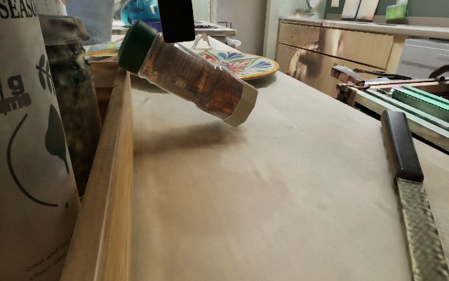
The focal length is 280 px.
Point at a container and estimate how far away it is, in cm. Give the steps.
Pixel: (169, 61)
Edge pixels: (147, 53), (251, 110)
Apparent size = √((251 - 147)² + (110 - 53)²) = 119 px
Actual size ≈ 9.6 cm
Depth = focal length · actual size / apparent size = 280 · 9.6 / 119 = 22.6 cm
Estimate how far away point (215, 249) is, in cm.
13.1
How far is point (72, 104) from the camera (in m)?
0.127
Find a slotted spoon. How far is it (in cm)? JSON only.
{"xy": [404, 173], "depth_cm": 17.5}
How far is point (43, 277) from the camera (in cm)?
9.3
